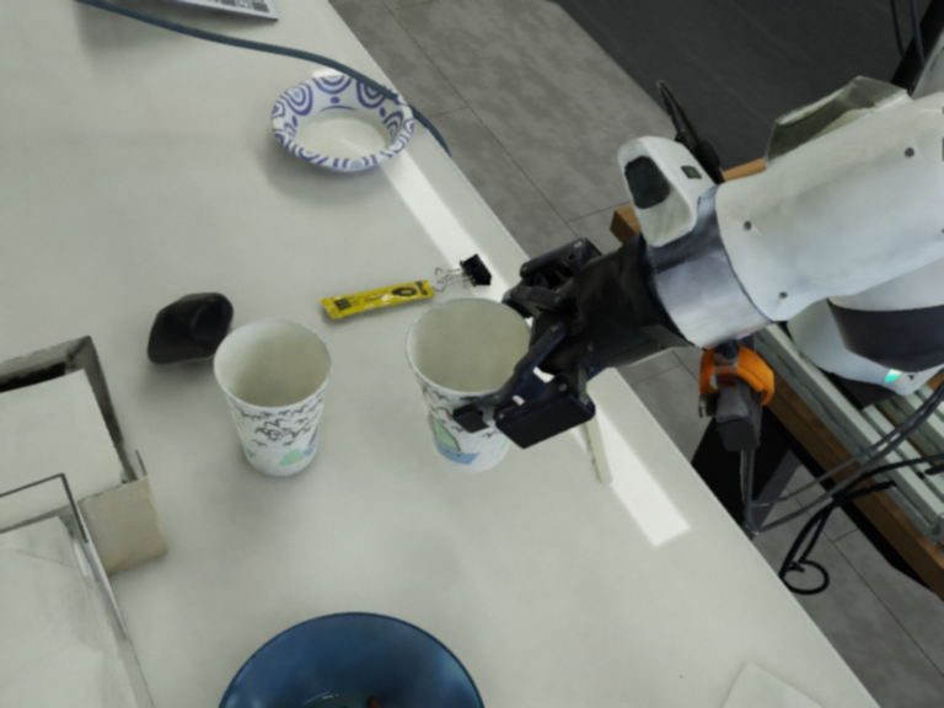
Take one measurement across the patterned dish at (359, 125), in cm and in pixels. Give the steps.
Real size ~ 14.9 cm
Edge pixels: (271, 123), (414, 123)
Apparent size = 414 - 271 = 143 px
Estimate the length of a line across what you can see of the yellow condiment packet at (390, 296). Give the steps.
Real size ~ 10.6 cm
Edge pixels: (325, 309), (431, 289)
Apparent size = sqrt((431 - 325)**2 + (309 - 289)**2) = 108 px
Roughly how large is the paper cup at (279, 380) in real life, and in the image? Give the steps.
Real size ~ 12.5 cm
Edge pixels: (255, 321), (311, 459)
Apparent size = sqrt((311 - 255)**2 + (459 - 321)**2) = 149 px
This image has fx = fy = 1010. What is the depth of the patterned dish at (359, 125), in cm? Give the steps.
Depth = focal length * real size / apparent size = 1010 * 14.9 / 143 = 105.2 cm
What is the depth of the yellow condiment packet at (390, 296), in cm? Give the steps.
Depth = focal length * real size / apparent size = 1010 * 10.6 / 108 = 99.1 cm
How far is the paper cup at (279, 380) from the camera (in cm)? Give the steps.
Depth = focal length * real size / apparent size = 1010 * 12.5 / 149 = 84.7 cm
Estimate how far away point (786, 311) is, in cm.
56.5
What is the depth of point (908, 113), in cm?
50.8
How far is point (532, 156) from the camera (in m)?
2.456
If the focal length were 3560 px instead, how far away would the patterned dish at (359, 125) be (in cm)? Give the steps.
Depth = focal length * real size / apparent size = 3560 * 14.9 / 143 = 370.9 cm
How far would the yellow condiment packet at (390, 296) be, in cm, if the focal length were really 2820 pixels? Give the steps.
Depth = focal length * real size / apparent size = 2820 * 10.6 / 108 = 276.8 cm
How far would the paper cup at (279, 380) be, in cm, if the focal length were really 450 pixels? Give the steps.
Depth = focal length * real size / apparent size = 450 * 12.5 / 149 = 37.8 cm
